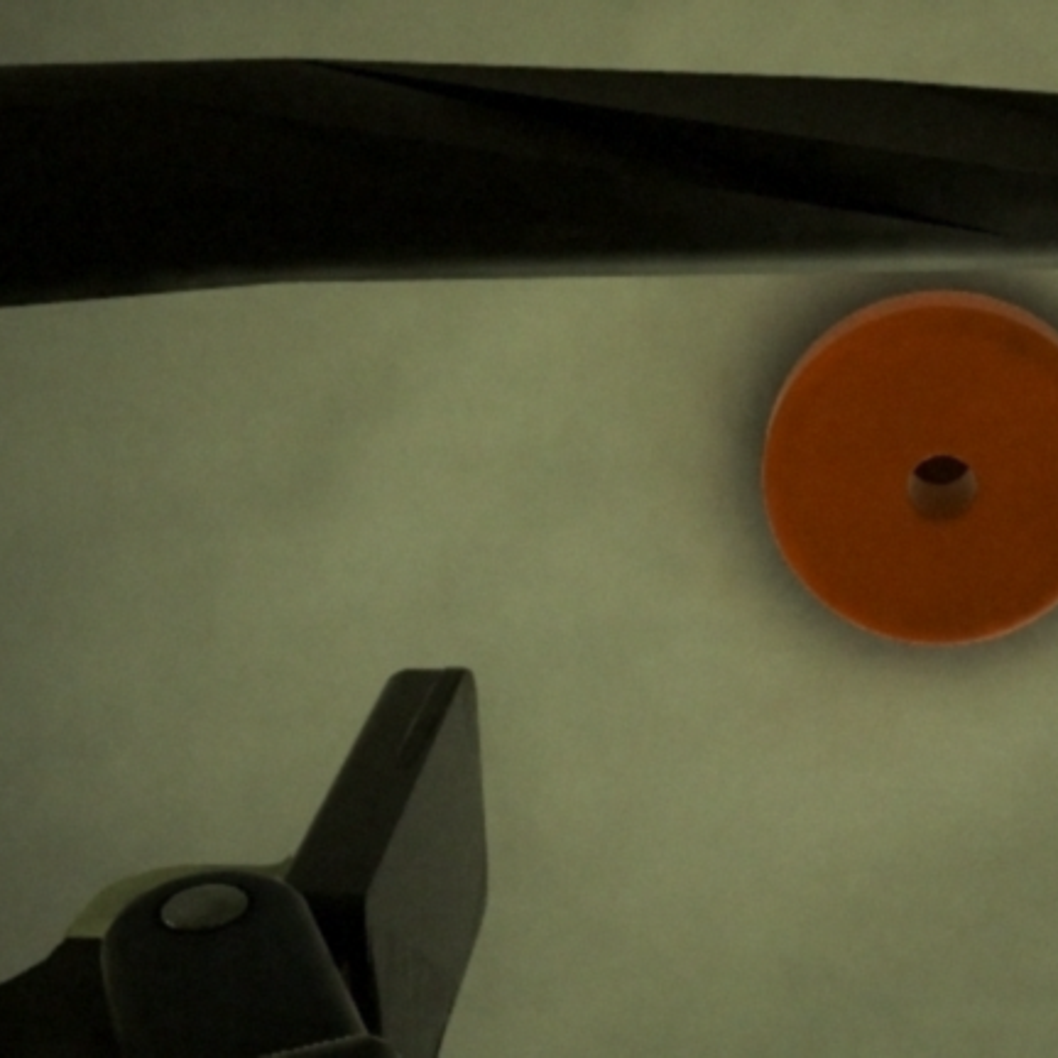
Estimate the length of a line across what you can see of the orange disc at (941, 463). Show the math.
Actual span ≈ 3.7 cm
Endpoints: (941, 292), (941, 644)
Span in pixels = 644 − 292 = 352 px
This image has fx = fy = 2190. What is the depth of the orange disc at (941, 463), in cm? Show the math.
Distance from the camera = focal length × actual span ÷ span in pixels = 2190 × 3.7 ÷ 352 = 23.0 cm
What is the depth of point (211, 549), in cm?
24.0
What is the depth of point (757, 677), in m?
0.24
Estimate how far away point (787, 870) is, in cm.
25.4
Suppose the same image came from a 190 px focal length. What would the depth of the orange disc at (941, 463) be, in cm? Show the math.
Distance from the camera = focal length × actual span ÷ span in pixels = 190 × 3.7 ÷ 352 = 2.0 cm
